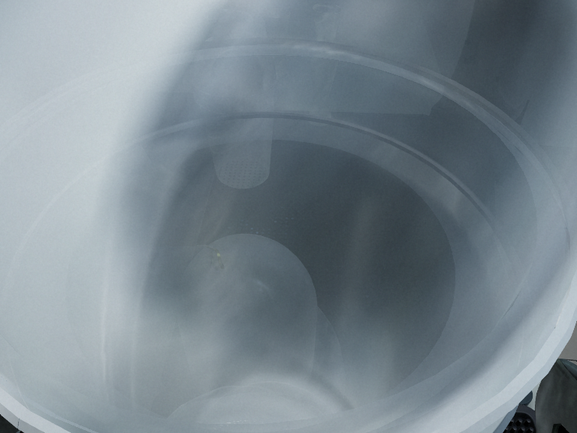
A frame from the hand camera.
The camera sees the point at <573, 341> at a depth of 145.2cm.
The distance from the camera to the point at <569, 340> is 145.4cm.
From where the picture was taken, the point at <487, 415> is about 4.3cm away.
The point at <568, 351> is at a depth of 142.6cm.
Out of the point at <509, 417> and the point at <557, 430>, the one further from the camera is the point at <557, 430>.
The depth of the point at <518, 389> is 4.4cm.
